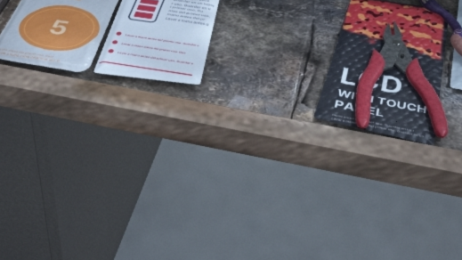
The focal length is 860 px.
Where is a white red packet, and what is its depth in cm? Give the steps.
Position in the image: (145, 28)
Endpoints: (116, 14), (210, 35)
Span in pixels = √((210 - 116)² + (35 - 14)²) = 96 px
Physical span ≈ 9.1 cm
Depth = focal length · physical span / span in pixels = 860 · 9.1 / 96 = 81.5 cm
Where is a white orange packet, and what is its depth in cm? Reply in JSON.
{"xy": [63, 28], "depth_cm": 76.9}
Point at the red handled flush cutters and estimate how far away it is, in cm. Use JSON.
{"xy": [383, 61], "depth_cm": 73.7}
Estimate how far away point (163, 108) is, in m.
0.694
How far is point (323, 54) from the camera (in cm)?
76.2
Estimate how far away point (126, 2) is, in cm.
80.3
